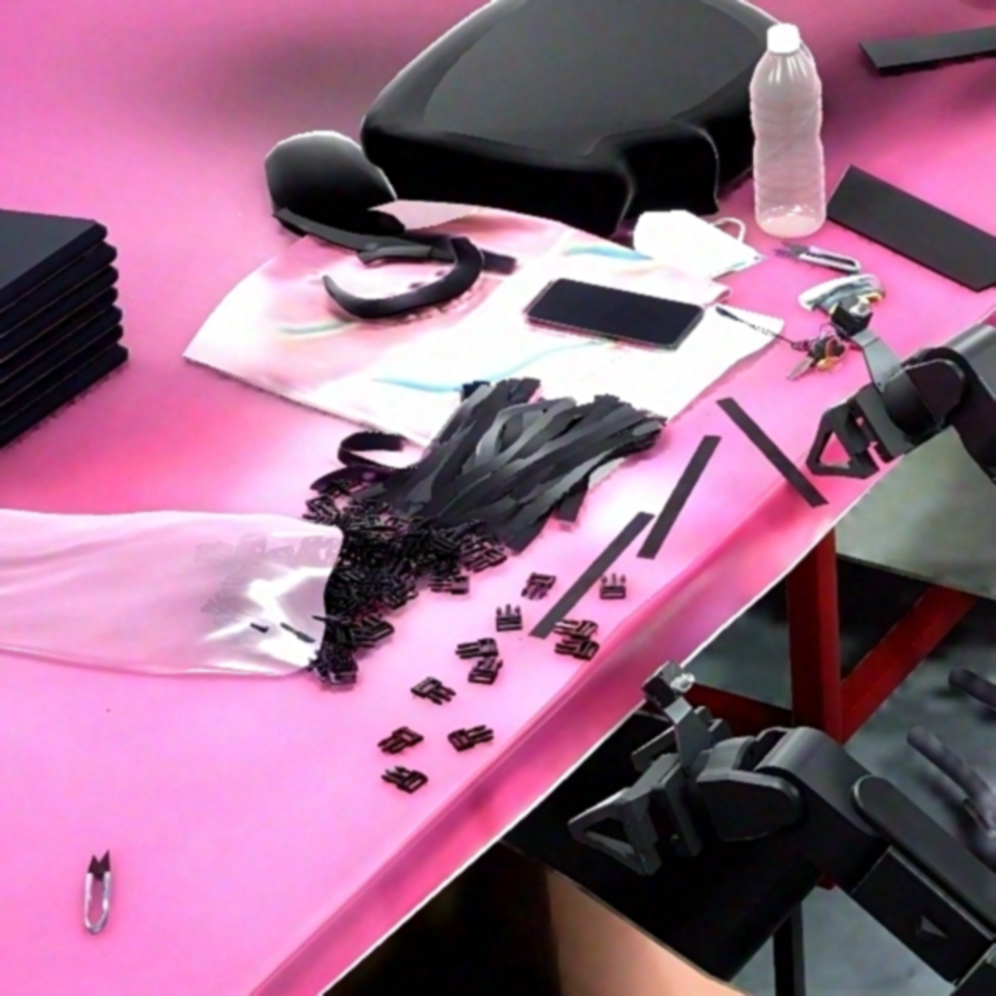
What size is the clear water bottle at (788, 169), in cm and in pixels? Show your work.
True size ≈ 19.1 cm
Opposite edges: (784, 53), (791, 237)
Size in the image = sqrt((791 - 784)^2 + (237 - 53)^2) = 184 px
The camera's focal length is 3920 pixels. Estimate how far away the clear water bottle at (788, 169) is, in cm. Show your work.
Distance = focal length * true size / size in the image = 3920 * 19.1 / 184 = 406.9 cm
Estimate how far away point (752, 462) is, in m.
3.54
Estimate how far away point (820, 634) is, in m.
4.01
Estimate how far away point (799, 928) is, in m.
3.63
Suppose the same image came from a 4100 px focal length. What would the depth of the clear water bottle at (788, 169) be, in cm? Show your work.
Distance = focal length * true size / size in the image = 4100 * 19.1 / 184 = 425.6 cm
